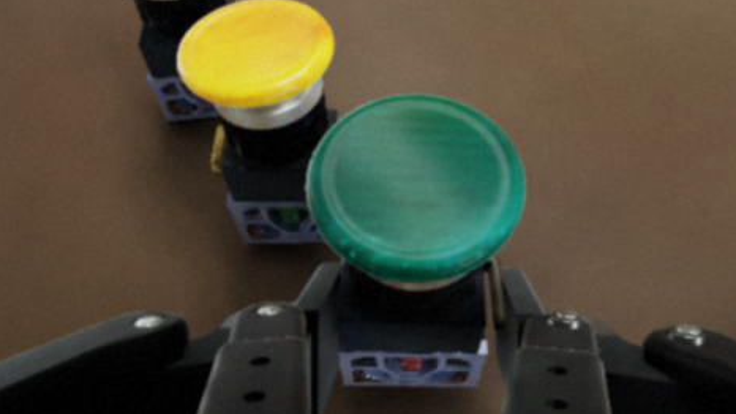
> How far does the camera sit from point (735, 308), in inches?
7.0
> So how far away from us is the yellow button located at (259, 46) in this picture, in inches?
5.7
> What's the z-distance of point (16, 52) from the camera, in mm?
272
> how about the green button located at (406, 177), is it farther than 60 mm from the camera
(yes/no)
Yes.
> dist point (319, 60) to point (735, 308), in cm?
14.5
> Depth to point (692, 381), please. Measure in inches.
3.5
